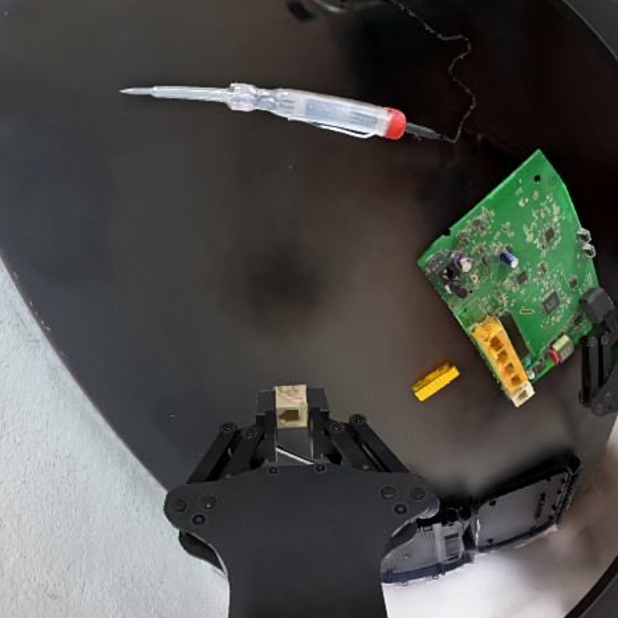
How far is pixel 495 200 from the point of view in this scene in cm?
17.0

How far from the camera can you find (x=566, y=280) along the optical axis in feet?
0.648

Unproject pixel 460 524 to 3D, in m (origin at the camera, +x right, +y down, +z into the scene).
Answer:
(0.159, 0.218, 0.301)

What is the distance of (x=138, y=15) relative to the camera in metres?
0.115

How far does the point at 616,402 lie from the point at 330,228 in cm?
22.3

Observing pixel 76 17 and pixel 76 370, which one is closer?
pixel 76 17

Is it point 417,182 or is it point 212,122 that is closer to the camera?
point 212,122

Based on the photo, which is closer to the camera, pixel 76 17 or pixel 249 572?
pixel 249 572

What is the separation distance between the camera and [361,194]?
16.7 centimetres

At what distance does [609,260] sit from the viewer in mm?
199

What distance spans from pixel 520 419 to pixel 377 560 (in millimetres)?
236

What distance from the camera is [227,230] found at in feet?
0.555

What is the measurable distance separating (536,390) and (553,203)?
15.0cm

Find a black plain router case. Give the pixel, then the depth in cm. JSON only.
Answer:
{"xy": [535, 504], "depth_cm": 32.6}

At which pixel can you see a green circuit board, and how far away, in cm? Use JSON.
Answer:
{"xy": [544, 242], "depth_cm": 18.4}

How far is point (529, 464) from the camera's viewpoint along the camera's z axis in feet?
0.976

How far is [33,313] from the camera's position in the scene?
177 mm

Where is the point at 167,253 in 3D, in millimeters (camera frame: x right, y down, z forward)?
(-71, -28, 171)

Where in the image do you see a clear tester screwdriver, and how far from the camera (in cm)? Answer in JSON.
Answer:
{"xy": [300, 102], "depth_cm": 13.5}
